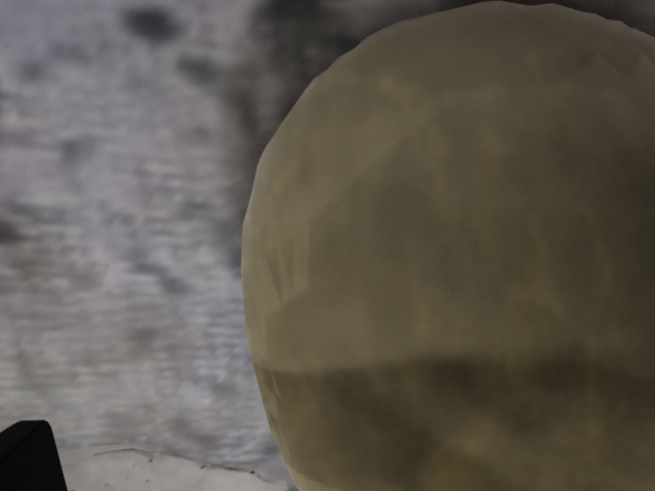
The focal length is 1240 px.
How much is the distance from pixel (273, 212) to the pale dough ball near (585, 398)? -> 3.0 cm
Camera distance of pixel (267, 172)? -> 10.7 cm
Length of the straight line joining pixel (412, 479) and pixel (459, 194)? -> 2.4 cm
Distance, pixel (267, 172) to pixel (540, 161)? -> 2.6 cm
Of the pale dough ball near (585, 398) and pixel (247, 152), which has the smaller depth? -> the pale dough ball near (585, 398)
From the camera, how far is pixel (273, 212)? -> 10.3 cm
